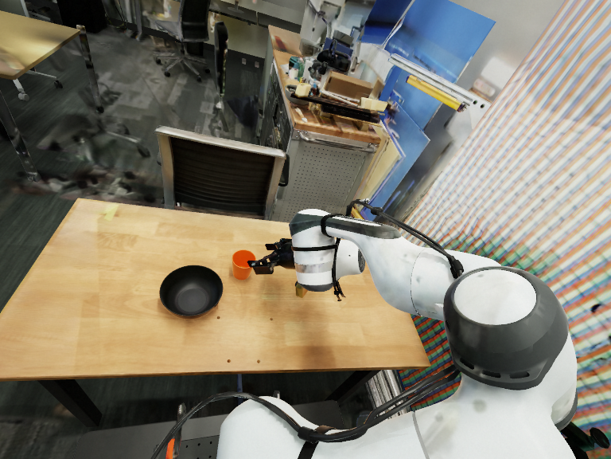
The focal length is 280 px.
**Question:** Tell me the distance between the orange cup at pixel [239, 268] and the point at [470, 286]. Use mm.
**Answer:** 724 millimetres

**Question:** The point at [470, 286] vs the point at [117, 260]: is the first one farther from the camera?
**Answer:** no

**Question:** What distance is there between the black bowl at pixel [200, 292] and the point at [251, 321]? Use mm.
**Answer:** 185 millimetres

**Question:** What depth would a depth sensor at the camera report for the orange cup at pixel [239, 268]? Use mm.
**Answer:** 905 millimetres

